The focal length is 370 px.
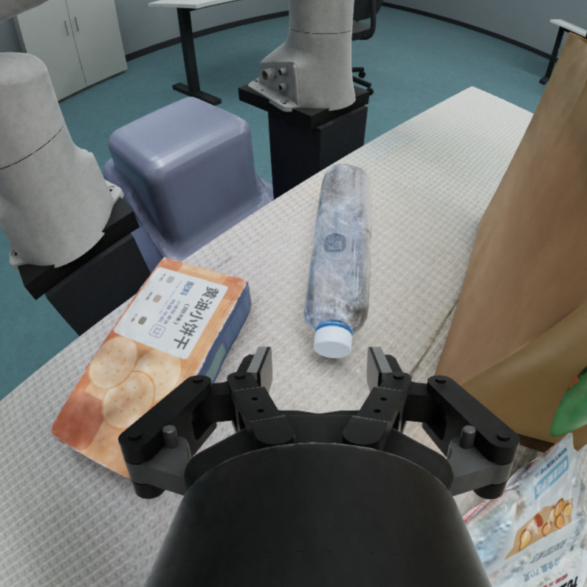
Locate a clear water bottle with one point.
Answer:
[344, 272]

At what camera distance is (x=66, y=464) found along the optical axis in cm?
27.0

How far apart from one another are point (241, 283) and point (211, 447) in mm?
225

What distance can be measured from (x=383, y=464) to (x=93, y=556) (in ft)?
1.02

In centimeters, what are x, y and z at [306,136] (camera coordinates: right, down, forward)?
(2.0, -28.5, 62.1)

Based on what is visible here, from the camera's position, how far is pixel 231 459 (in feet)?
0.25

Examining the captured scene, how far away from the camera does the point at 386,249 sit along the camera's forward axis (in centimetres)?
41.2

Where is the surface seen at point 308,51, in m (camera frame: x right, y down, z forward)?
(0.018, -0.396, 0.507)

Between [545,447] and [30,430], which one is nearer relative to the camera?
[545,447]

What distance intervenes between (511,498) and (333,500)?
0.23 metres

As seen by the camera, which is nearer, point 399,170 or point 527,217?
point 527,217

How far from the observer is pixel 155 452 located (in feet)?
0.37

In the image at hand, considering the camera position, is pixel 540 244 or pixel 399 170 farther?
pixel 399 170

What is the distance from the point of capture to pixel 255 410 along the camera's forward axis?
0.12 meters

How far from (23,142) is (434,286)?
46.0 centimetres

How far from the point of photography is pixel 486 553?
0.598 ft

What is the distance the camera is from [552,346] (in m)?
0.18

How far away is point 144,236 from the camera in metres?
0.64
